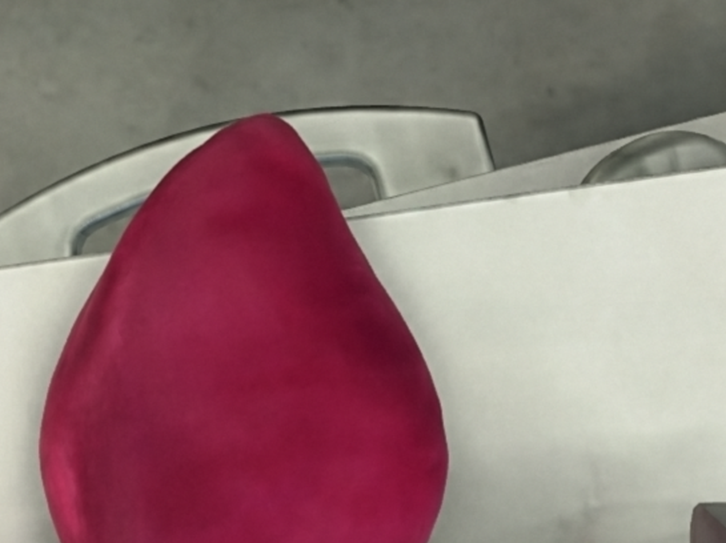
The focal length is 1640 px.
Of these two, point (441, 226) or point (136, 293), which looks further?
point (441, 226)

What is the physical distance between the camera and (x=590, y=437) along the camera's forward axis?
10.05 inches

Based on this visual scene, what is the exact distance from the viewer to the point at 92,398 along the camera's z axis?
0.220 meters

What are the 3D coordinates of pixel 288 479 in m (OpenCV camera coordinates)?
(-0.009, 0.026, 0.202)

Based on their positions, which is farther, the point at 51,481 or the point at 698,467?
the point at 698,467

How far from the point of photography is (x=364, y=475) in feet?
0.664

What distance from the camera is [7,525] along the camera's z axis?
0.827 ft

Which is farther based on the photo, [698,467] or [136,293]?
[698,467]

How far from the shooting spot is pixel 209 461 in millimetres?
206

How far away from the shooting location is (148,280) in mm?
215

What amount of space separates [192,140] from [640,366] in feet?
0.489

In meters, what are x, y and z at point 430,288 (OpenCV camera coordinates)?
(0.011, 0.003, 0.257)

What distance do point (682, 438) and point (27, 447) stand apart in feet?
0.333

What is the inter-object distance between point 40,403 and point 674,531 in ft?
0.328

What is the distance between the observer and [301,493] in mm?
202

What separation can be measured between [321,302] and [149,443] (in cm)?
2.9

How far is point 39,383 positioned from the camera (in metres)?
0.254
